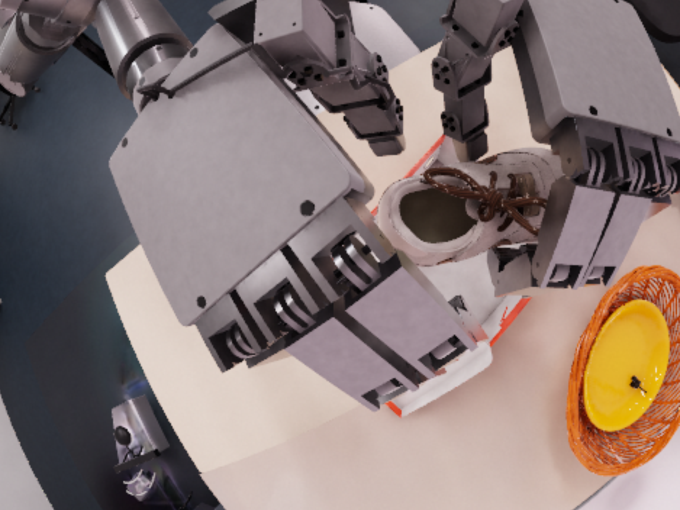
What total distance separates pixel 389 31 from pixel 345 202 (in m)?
1.003

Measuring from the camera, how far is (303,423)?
45.2 centimetres

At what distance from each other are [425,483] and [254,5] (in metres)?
0.564

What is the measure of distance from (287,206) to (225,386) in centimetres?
45.3

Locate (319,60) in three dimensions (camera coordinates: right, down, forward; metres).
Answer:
(-0.007, -0.076, 0.117)

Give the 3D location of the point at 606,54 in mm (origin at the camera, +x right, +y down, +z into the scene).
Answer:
(140, -97, 113)

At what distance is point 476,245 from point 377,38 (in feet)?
3.002

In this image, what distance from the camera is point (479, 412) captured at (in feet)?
1.376

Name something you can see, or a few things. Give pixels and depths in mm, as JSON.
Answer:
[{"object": "yellow plate", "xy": [643, 341], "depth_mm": 376}, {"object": "orange wicker basket", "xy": [574, 397], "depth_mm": 334}]

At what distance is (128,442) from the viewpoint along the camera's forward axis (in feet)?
3.588

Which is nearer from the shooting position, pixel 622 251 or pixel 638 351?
pixel 622 251

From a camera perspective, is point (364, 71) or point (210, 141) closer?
point (210, 141)

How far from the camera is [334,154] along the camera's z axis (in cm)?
10.4

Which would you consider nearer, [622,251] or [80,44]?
[622,251]

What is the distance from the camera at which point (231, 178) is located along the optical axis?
0.117 meters

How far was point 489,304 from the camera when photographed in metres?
0.433

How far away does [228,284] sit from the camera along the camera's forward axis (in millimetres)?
120

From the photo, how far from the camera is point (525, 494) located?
38.8cm
